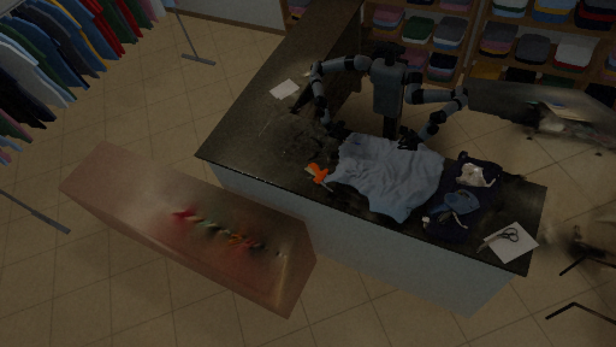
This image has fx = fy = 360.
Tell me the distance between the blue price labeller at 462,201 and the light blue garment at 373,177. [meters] About 0.47 metres
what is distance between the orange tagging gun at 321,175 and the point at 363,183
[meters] About 0.25 metres
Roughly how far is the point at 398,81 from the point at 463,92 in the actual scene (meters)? About 0.36 metres
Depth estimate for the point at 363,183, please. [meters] About 1.98 metres
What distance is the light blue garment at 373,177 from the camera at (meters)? About 2.00 metres
